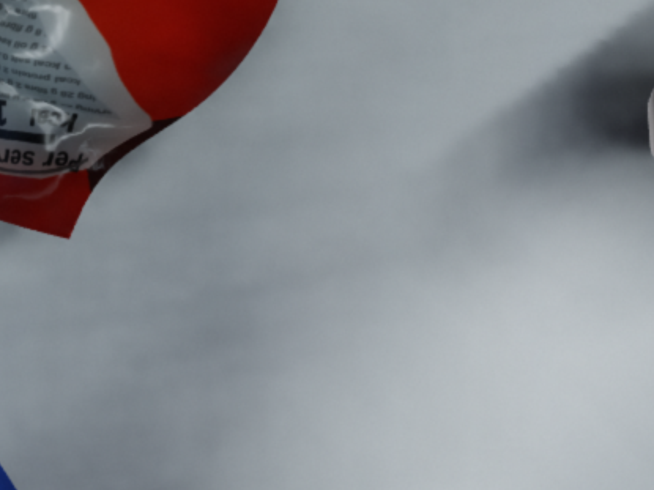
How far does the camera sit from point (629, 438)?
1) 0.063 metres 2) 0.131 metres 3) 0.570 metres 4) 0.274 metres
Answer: 4
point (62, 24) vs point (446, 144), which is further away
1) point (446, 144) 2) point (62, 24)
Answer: 1
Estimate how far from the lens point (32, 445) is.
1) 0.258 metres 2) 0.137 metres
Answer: 1
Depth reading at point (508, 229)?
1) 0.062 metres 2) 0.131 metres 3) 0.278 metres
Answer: 3
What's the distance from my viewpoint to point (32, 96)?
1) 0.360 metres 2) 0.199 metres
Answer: 2
